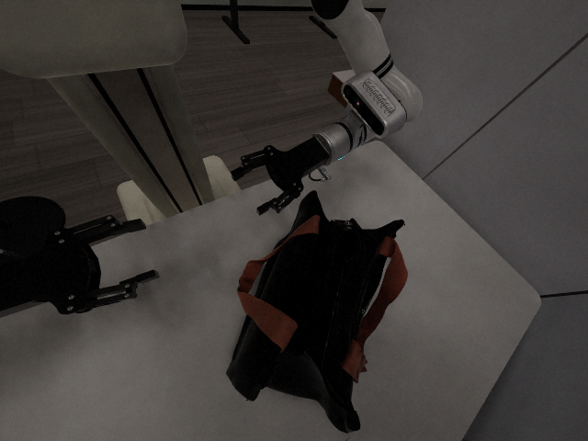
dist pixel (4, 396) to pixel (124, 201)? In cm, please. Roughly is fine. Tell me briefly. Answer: Close to 76 cm.
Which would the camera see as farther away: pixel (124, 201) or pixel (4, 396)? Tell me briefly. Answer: Pixel (124, 201) is further.
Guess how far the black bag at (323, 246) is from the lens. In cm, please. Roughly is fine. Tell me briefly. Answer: Estimated at 23 cm.
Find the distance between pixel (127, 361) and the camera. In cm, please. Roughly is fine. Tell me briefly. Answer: I'd say 29 cm.
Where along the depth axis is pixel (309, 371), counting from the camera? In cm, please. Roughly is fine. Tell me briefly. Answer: Roughly 23 cm from the viewpoint.
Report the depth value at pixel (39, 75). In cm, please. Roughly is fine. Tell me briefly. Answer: Maybe 21 cm.
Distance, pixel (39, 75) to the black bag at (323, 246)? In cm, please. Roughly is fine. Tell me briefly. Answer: Straight line: 37 cm.
